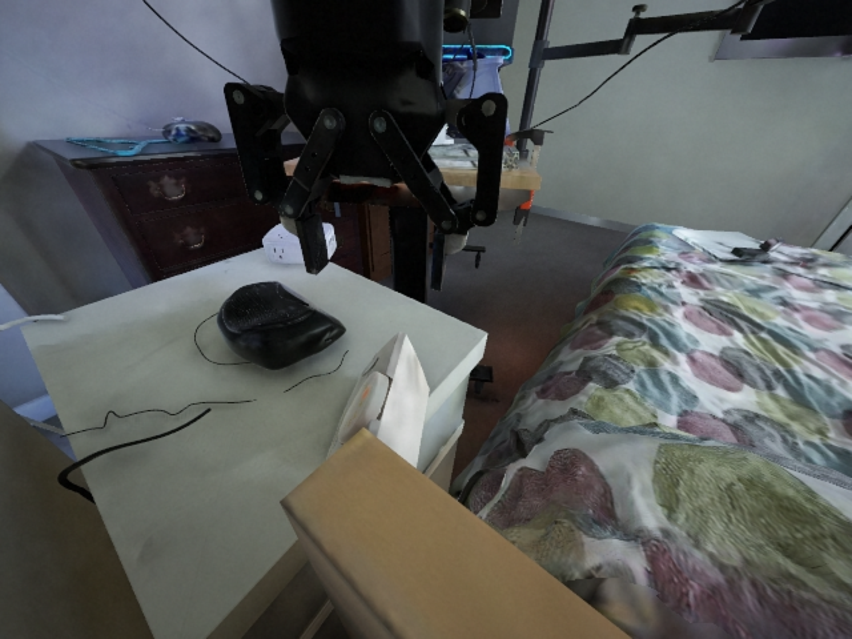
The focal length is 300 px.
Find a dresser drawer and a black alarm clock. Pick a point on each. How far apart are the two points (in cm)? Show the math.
Dresser drawer: at (181, 248), depth ≈ 93.0 cm
Black alarm clock: at (249, 322), depth ≈ 30.7 cm
Difference in the image plane ≈ 61.7 cm
Depth difference = 93.0 − 30.7 = 62.3 cm
Distance = √(difference in the image plane² + depth difference²) = √(61.7² + 62.3²) = 87.7 cm
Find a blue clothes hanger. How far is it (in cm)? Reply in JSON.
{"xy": [100, 140], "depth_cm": 90.6}
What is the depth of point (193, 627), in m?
0.17
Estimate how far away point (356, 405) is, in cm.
21.9
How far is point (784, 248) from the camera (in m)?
1.27
